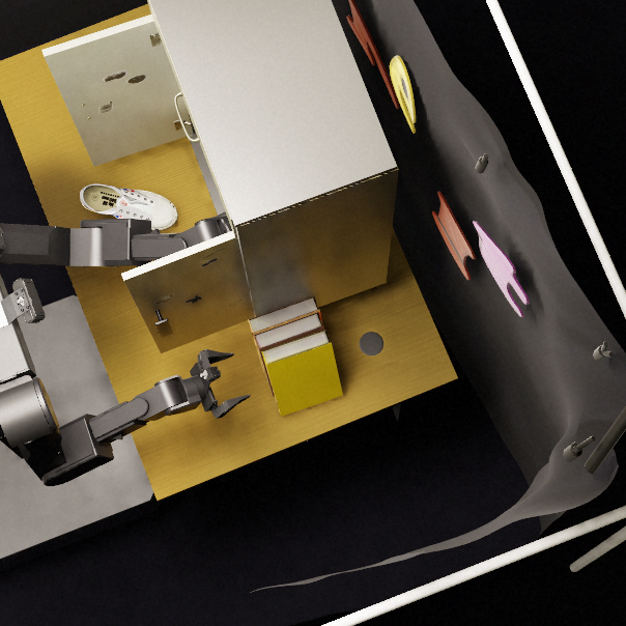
Question: The grey cabinet at [302, 169] is it farther from camera than the white canvas shoe at [104, 203]? Yes or no?
Answer: No

Question: Pixel [565, 571] is it farther from camera than the yellow book at [311, 376]? Yes or no?
Answer: Yes

Question: Pixel [427, 528] is it farther from camera than the tan book at [284, 318]? Yes or no?
Answer: Yes

Question: The brown book at [312, 323] is it farther from camera than pixel [2, 533]? Yes or no?
Answer: No

Question: Pixel [218, 303] is it farther from camera than pixel [19, 613]? Yes or no?
Answer: No

Question: Pixel [431, 573] is it farther from camera than pixel [336, 261]? Yes or no?
Answer: Yes

